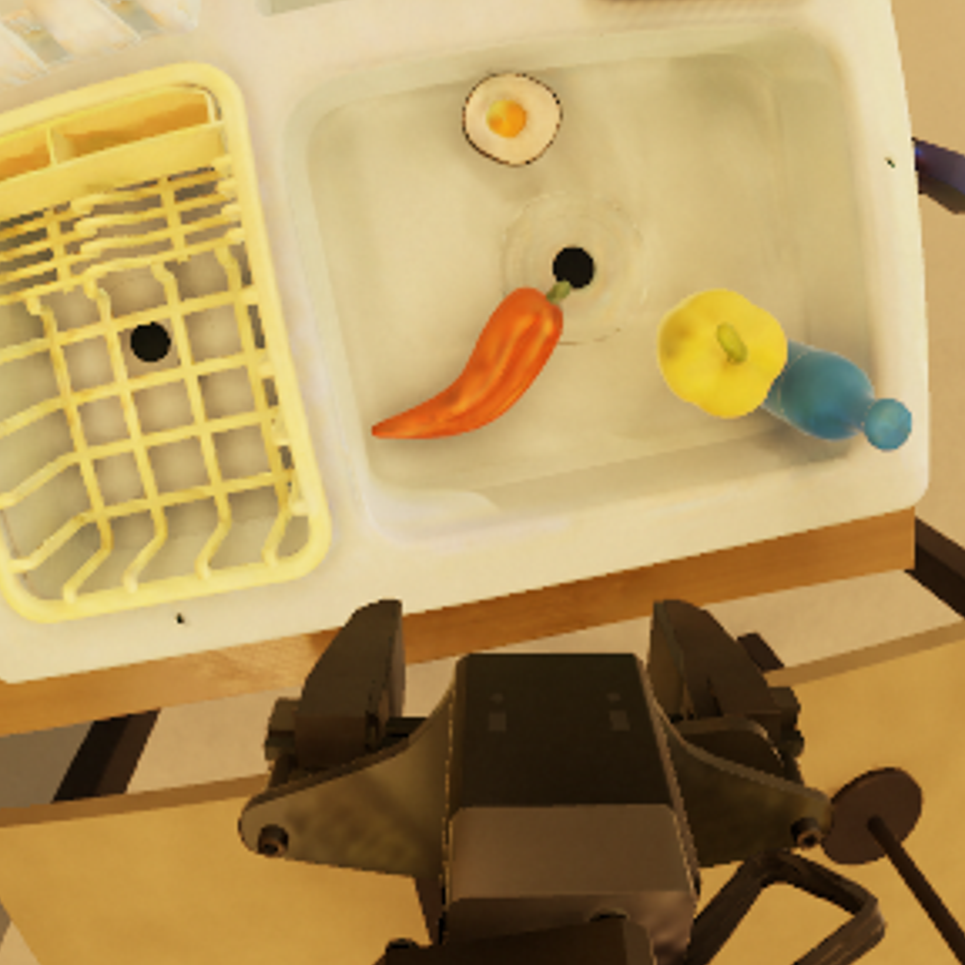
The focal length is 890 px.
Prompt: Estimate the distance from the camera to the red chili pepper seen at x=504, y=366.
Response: 333 mm.

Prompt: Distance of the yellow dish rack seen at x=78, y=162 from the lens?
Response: 256 mm.

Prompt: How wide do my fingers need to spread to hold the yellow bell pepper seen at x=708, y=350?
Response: 46 mm.

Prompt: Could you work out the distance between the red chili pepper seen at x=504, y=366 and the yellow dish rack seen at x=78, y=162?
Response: 172 mm.

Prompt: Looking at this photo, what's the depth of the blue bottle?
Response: 303 mm.

